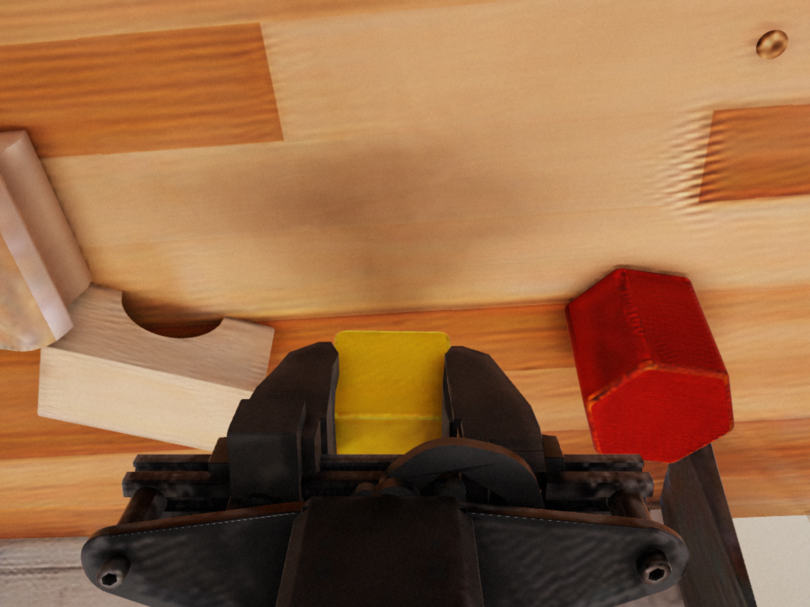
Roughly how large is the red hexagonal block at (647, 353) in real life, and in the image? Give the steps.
True span ~ 5.6 cm
Opposite edges: (630, 268), (671, 463)
Span in the image = sqrt((671 - 630)**2 + (463 - 268)**2) = 199 px
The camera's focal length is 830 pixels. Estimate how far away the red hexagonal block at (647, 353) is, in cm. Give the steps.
Depth = focal length * true span / span in the image = 830 * 5.6 / 199 = 23.4 cm
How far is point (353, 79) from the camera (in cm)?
20.5
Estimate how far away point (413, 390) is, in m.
0.19
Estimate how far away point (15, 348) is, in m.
0.22
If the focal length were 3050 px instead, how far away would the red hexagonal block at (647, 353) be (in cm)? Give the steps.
Depth = focal length * true span / span in the image = 3050 * 5.6 / 199 = 85.8 cm
